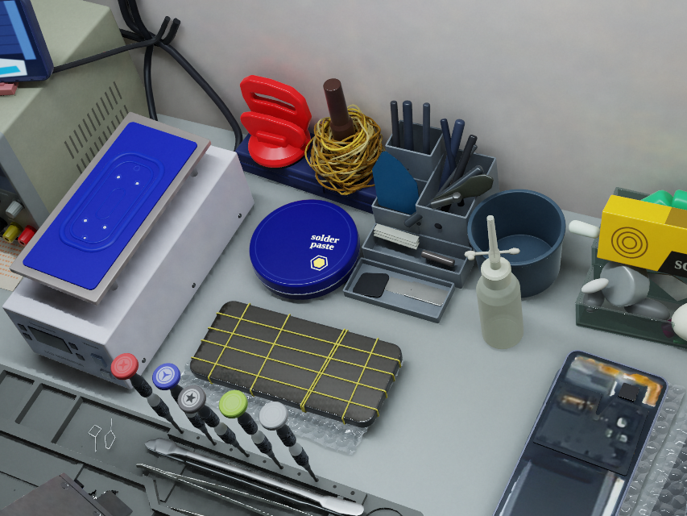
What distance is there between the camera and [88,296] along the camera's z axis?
88.1cm

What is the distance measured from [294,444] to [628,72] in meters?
0.358

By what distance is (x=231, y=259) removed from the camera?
1013 mm

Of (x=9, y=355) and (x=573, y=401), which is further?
(x=9, y=355)

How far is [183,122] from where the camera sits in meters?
1.128

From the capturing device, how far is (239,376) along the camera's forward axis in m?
0.914

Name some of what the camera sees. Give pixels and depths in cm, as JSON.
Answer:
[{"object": "screen separator machine", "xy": [159, 183], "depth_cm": 93.8}, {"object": "grey desk organizer", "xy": [404, 236], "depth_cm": 96.6}, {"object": "container", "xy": [644, 270], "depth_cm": 87.2}, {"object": "green-capped screwdriver", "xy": [233, 403], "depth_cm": 77.4}, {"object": "black rectangular slab", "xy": [285, 359], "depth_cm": 91.6}, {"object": "white-capped screwdriver", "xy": [270, 412], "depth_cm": 76.6}]

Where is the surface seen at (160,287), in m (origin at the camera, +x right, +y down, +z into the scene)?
(-0.148, 0.024, 0.938)

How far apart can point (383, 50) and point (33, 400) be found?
40.4 cm

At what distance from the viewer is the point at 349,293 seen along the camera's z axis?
960 mm

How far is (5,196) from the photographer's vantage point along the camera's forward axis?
1.003m

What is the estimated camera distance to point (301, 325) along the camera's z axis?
36.74 inches

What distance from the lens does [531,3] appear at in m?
0.825

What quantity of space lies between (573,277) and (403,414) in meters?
0.182

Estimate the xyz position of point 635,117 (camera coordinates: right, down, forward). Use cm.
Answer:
(22.0, -10.6, 86.9)

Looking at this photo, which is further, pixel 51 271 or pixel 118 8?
pixel 118 8

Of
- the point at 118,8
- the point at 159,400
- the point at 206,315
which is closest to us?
the point at 159,400

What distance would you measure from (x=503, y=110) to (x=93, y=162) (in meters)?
0.342
